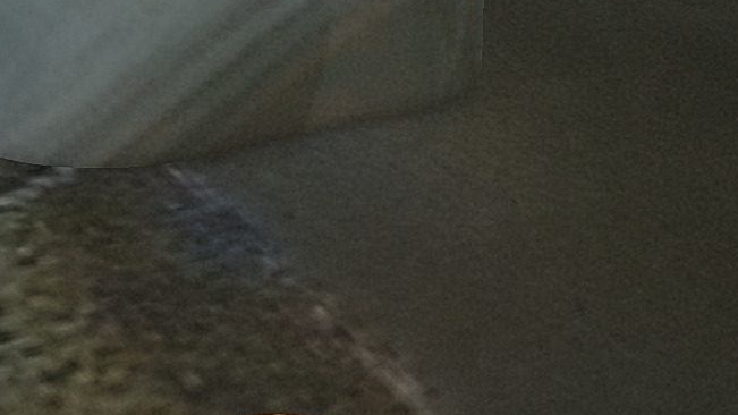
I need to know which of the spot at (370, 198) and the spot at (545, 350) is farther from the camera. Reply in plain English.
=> The spot at (370, 198).
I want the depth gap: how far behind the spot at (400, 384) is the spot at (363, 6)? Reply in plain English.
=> The gap is 13.9 centimeters.
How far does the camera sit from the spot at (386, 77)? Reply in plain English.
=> I'd estimate 61.6 centimeters.
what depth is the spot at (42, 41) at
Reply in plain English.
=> It's 51.3 centimeters away.
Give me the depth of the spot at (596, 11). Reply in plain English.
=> Depth: 98.4 centimeters.
